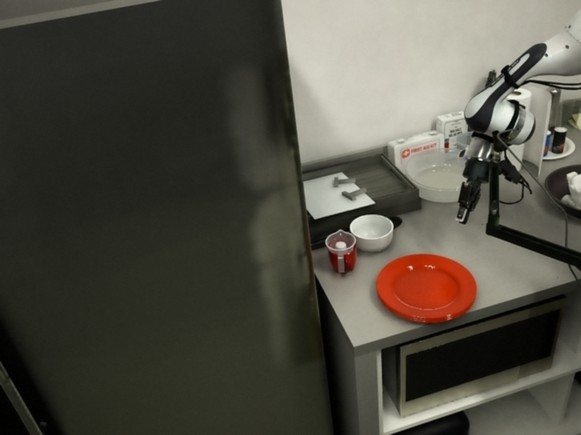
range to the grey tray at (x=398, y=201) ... 6 ft
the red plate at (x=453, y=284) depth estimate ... 5 ft
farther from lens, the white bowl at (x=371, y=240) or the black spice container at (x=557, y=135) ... The black spice container
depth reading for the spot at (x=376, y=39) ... 6 ft
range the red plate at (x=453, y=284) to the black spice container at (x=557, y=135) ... 3 ft
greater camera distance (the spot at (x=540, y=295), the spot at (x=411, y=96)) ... The spot at (x=411, y=96)
